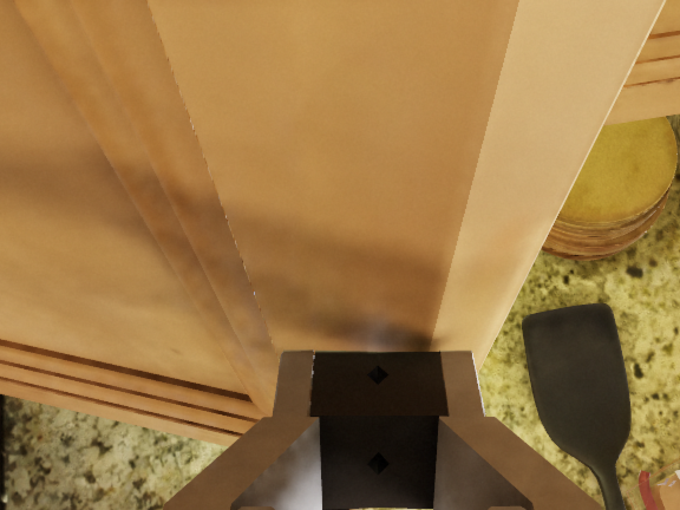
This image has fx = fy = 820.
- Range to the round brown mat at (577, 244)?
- 821 millimetres.
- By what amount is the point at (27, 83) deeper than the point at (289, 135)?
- Close to 24 millimetres.
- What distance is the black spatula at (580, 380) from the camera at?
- Somewhere near 806 millimetres.
